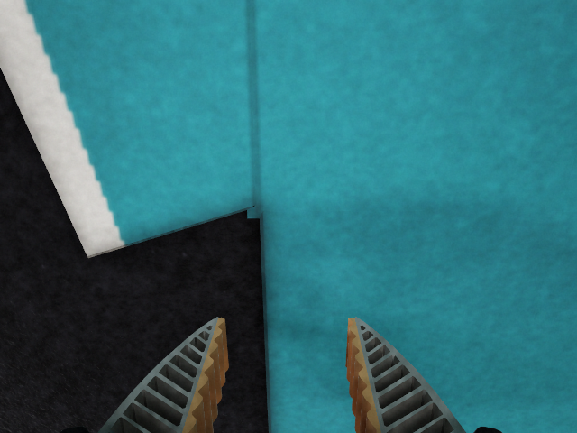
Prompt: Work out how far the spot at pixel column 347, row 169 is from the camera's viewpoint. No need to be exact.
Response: 10cm

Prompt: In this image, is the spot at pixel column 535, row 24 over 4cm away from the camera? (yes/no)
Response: yes

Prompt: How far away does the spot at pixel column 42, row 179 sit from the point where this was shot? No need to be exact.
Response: 11cm

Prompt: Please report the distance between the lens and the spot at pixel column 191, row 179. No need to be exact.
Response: 10cm

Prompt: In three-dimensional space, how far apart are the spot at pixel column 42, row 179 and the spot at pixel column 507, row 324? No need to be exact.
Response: 14cm

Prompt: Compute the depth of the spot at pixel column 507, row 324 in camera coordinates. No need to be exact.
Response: 12cm

